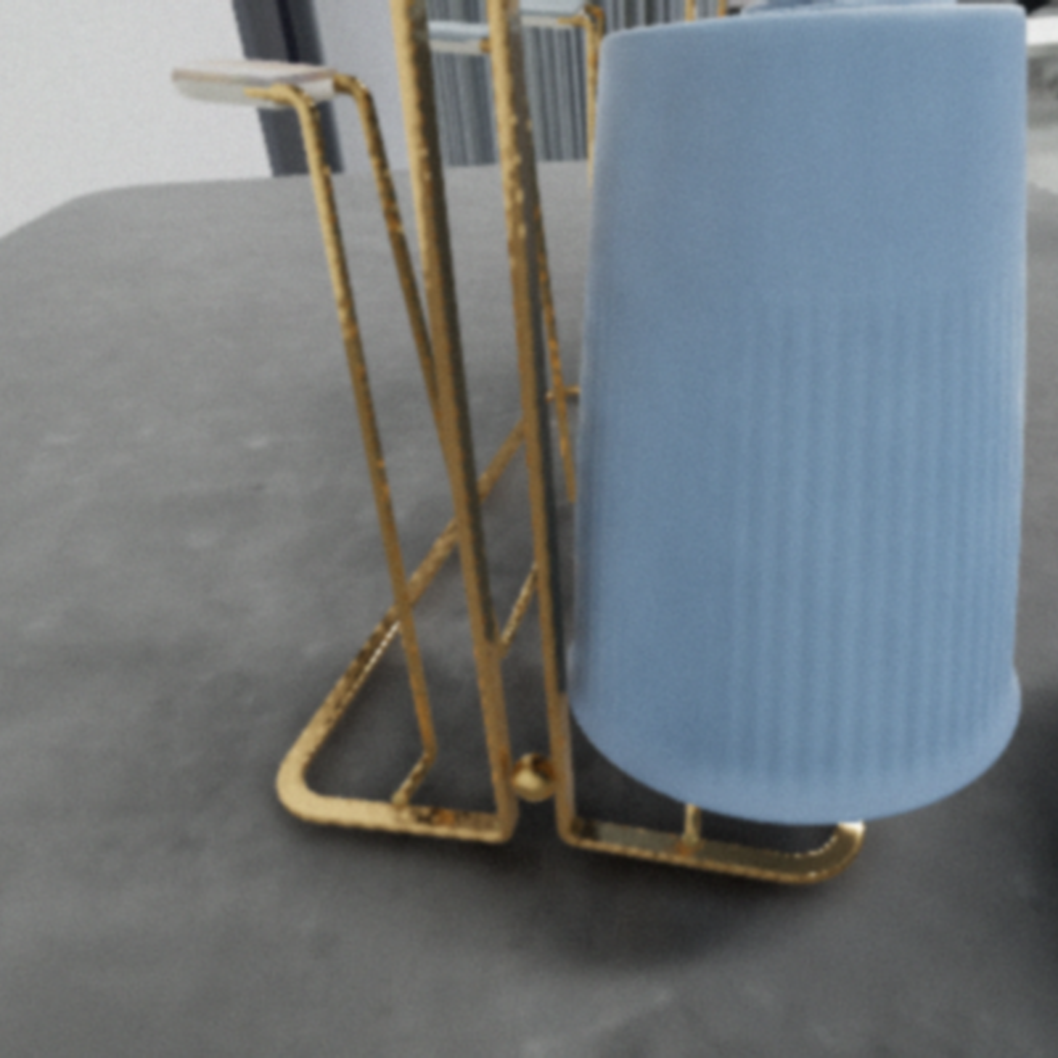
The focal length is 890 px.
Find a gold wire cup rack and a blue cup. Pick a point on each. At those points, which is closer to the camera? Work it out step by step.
Gold wire cup rack: at (532, 776), depth ≈ 17.2 cm
Blue cup: at (744, 474), depth ≈ 11.8 cm
Compare the depths: 11.8 < 17.2
Closer to the camera: blue cup
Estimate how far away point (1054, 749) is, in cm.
20.6
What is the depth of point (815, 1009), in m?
0.158
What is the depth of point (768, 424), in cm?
11.5
